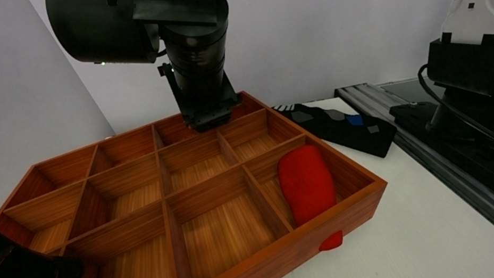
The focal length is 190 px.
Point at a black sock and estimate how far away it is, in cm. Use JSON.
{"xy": [356, 131], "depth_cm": 35.7}
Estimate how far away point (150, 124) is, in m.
0.308
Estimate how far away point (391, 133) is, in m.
0.331
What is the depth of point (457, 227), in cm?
20.5
